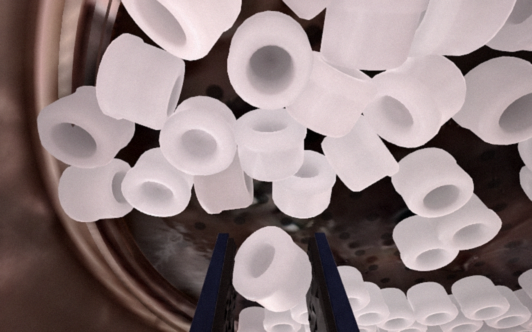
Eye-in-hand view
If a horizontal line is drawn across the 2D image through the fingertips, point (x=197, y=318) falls below it.
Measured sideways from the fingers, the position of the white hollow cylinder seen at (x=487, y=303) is 5 inches right.
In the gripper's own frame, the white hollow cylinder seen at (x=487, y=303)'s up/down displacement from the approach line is 2 inches down.
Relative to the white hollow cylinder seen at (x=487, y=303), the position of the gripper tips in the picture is higher.
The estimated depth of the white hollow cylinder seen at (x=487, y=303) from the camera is 6 inches.
